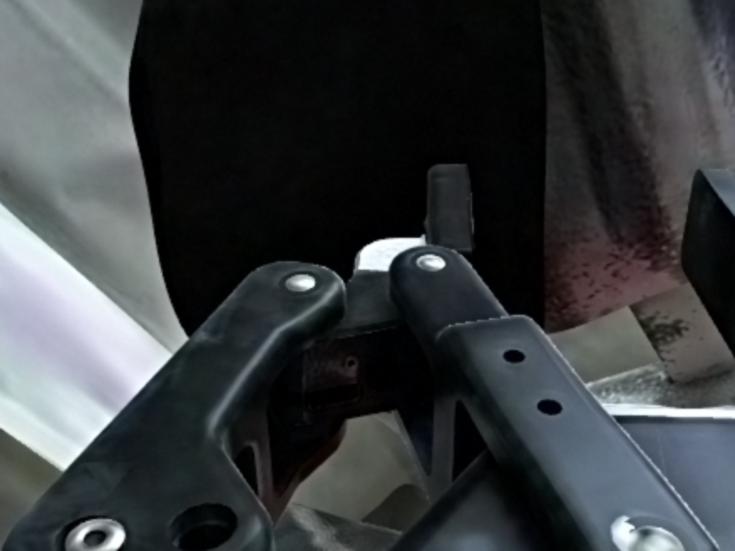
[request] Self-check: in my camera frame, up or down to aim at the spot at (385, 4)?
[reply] up
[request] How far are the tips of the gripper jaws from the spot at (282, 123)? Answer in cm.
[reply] 12.3
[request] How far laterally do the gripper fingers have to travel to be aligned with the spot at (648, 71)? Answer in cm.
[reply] right 3.6
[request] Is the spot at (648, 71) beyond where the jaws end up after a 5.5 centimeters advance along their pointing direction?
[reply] yes
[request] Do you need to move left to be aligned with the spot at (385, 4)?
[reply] yes
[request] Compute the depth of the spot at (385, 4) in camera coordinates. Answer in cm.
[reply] 24.8
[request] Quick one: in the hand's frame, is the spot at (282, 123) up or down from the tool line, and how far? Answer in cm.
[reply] down 1.8
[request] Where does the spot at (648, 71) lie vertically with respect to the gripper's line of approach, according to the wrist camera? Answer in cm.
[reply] up 0.3
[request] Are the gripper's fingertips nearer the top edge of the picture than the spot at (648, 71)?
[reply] no
